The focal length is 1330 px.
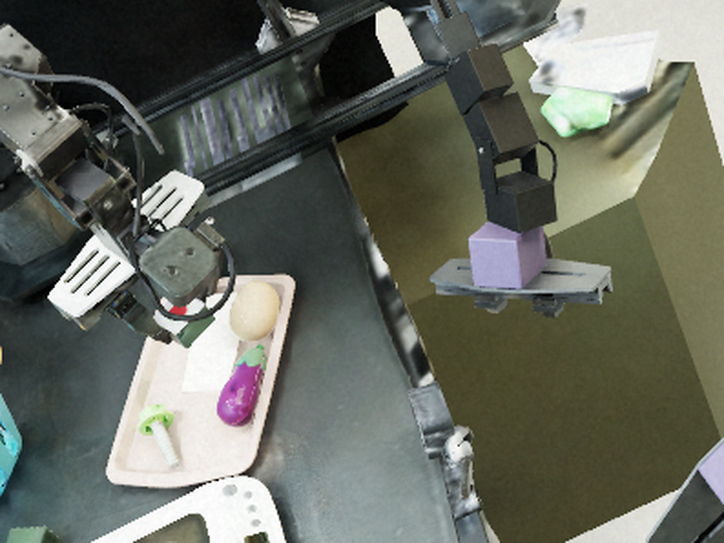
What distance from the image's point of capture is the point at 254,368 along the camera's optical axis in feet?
3.881

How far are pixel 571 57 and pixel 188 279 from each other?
74.6 cm

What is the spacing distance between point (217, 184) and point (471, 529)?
0.529 metres

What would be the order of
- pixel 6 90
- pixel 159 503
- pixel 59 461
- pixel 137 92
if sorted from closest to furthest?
pixel 6 90, pixel 159 503, pixel 59 461, pixel 137 92

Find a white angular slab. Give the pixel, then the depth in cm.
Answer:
(595, 61), 156.9 cm

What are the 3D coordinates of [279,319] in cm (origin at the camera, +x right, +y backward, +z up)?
(-7.5, -122.8, -4.4)

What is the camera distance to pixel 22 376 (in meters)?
1.335

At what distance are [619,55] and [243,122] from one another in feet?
1.491

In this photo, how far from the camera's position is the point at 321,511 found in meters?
1.090

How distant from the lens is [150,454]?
1199 mm

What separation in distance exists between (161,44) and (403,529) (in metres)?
0.728

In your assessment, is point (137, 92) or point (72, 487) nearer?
point (72, 487)

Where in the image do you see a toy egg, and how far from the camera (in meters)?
(256, 308), 1.207 meters

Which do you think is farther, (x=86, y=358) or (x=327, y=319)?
(x=86, y=358)

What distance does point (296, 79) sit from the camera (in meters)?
1.478

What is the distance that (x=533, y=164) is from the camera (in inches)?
41.08

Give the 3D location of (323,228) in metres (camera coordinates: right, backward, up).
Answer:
(-0.037, -1.304, 0.042)

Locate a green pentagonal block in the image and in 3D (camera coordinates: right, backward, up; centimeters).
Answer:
(579, 108), at (25.0, -152.2, 18.8)

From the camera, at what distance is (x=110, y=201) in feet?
3.338

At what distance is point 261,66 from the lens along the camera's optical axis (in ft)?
4.957
